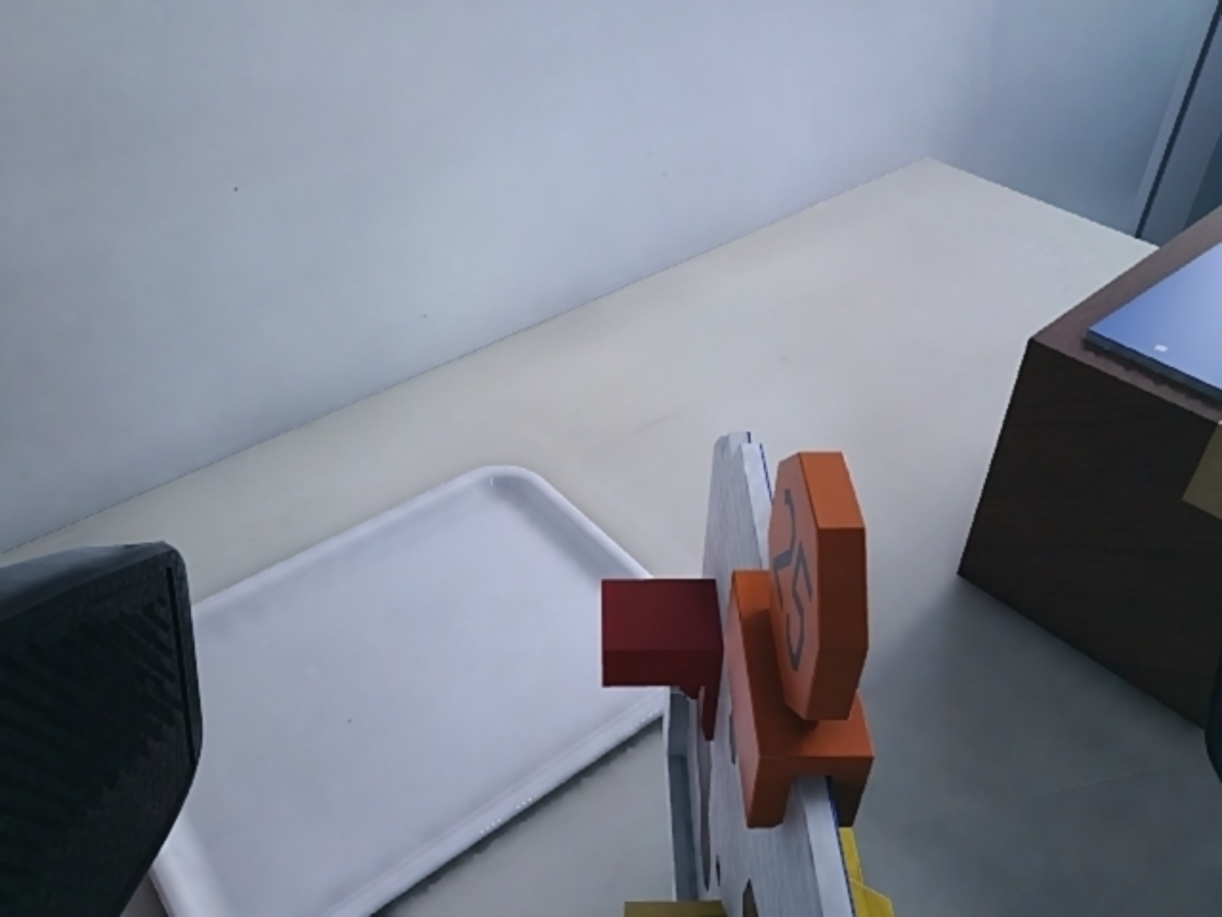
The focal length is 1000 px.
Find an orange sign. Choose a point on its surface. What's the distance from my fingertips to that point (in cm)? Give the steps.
Where the fingertips would meet: at (707, 648), depth ≈ 8.9 cm
Orange sign: at (804, 654), depth ≈ 14.7 cm
Ahead = object depth − fingertip depth = 14.7 − 8.9 = 5.8 cm
Right of the fingertips ≈ 2.0 cm
Down from the fingertips ≈ 1.2 cm
Straight-line distance = √(ahead² + right² + down²) = √(5.8² + 2.0² + 1.2²) = 6.3 cm
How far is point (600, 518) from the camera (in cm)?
57.2
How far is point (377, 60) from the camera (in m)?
0.550
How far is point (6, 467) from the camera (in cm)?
53.3
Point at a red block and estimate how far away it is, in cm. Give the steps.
Location: (667, 640)
Opposite edges: (601, 660), (723, 660)
Span in the image = 723 − 601 = 122 px
Real span ≈ 3.0 cm
Distance from the camera = focal length × real span ÷ span in the image = 1000 × 3.0 ÷ 122 = 24.6 cm
